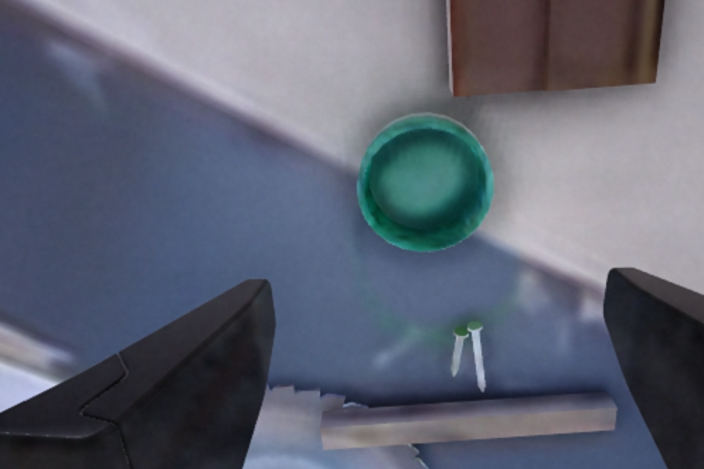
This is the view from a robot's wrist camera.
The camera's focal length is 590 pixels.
- Check the distance from my fingertips to the wooden stick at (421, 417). A rough figure will do.
- ~0.11 metres.
- Where does the spot at (645, 68) sit laterally compared with the fingertips? A rough figure will do.
- Right 0.05 metres.
- Tell me the end-effector-frame translation to the green bottle cap. A rough figure will do.
- Right 0.01 metres, up 0.00 metres, forward 0.07 metres.
- What is the current distance between the fingertips and the spot at (448, 199)? A rough figure will do.
- ~0.07 metres.
- how far do I still have to push forward to be even with the spot at (645, 68)
A rough figure will do.
- ~0.06 metres.
